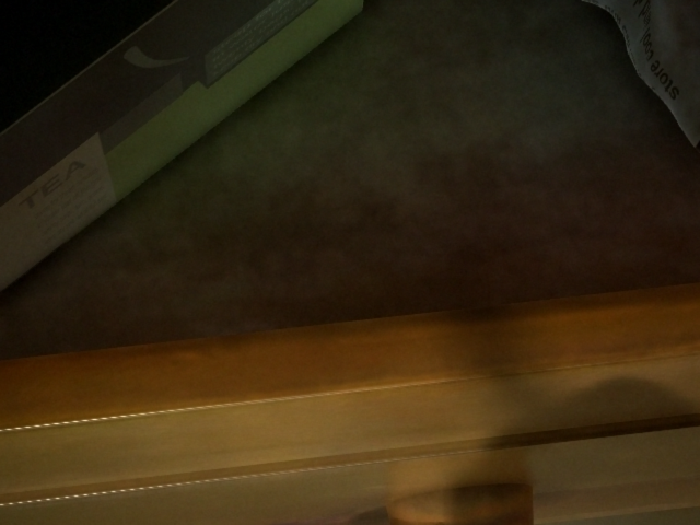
<question>Let me know whether the point at x=345, y=369 is farther from the camera than 10 cm.</question>
<answer>yes</answer>
<question>depth of the point at x=300, y=321
I need it in cm.</question>
<answer>39.9 cm</answer>
<question>depth of the point at x=158, y=308
I need it in cm.</question>
<answer>40.0 cm</answer>
<question>I need to know which is nearer the camera, the point at x=198, y=281 or the point at x=585, y=452.</question>
<answer>the point at x=585, y=452</answer>
<question>What is the direct line distance between the point at x=158, y=308 and the point at x=300, y=321 (cm)?</question>
<answer>3.1 cm</answer>
<question>Is the point at x=420, y=404 set back farther from the camera than the point at x=526, y=187?</question>
<answer>no</answer>
